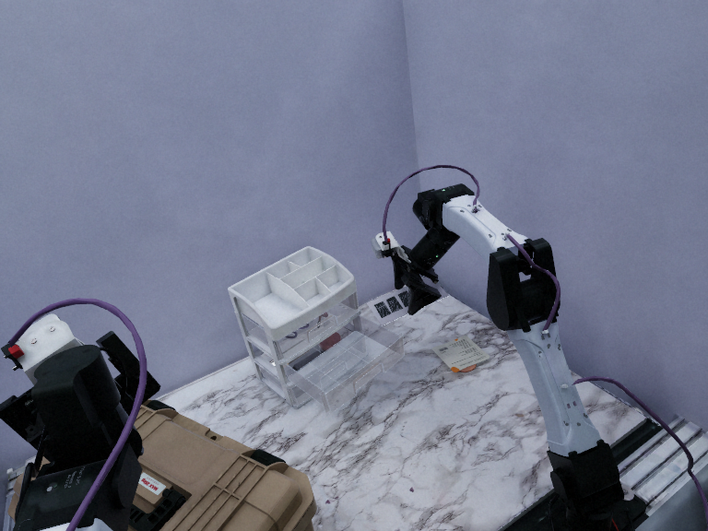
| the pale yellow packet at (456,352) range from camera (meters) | 1.143 |
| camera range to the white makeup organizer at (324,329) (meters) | 1.067 |
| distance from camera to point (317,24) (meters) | 1.048 |
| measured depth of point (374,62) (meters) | 1.148 |
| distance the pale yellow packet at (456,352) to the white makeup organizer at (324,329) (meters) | 0.330 |
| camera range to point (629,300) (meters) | 0.902 |
